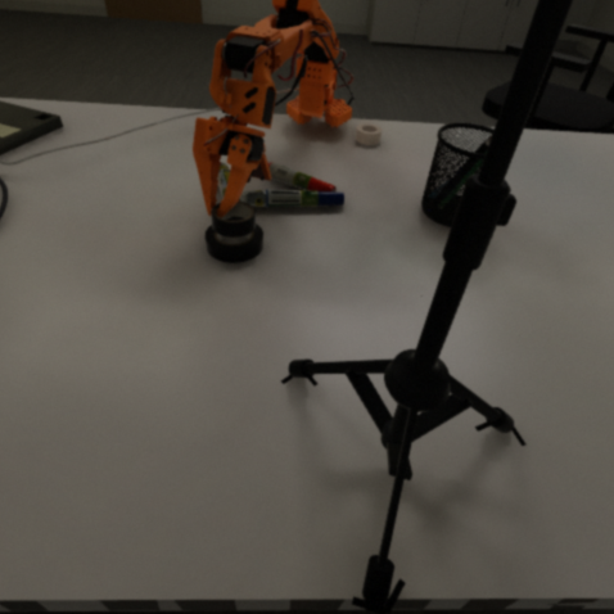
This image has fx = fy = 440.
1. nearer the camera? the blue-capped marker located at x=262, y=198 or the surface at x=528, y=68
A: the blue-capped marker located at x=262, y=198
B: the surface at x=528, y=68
B: the surface at x=528, y=68
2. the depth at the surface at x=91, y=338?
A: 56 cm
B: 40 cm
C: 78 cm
B: 40 cm
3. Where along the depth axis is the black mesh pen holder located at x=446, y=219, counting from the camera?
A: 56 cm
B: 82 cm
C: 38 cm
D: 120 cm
A: 56 cm
